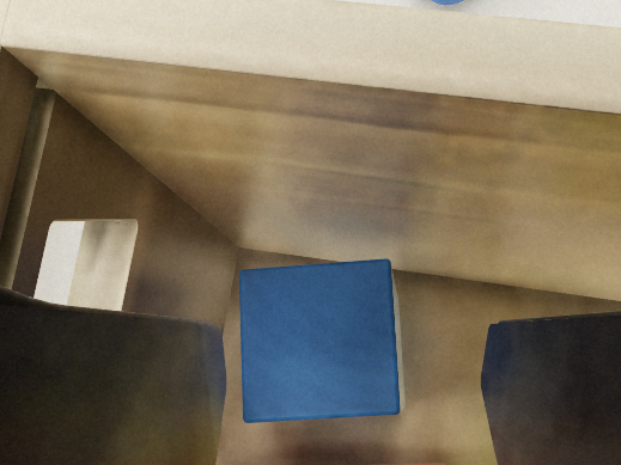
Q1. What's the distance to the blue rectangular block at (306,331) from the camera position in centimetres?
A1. It's about 15.2 cm away.

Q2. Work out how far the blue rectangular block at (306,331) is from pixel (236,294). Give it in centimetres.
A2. About 6.8 cm, straight-line.

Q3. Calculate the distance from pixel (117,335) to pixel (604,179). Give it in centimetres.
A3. Roughly 7.3 cm in a straight line.

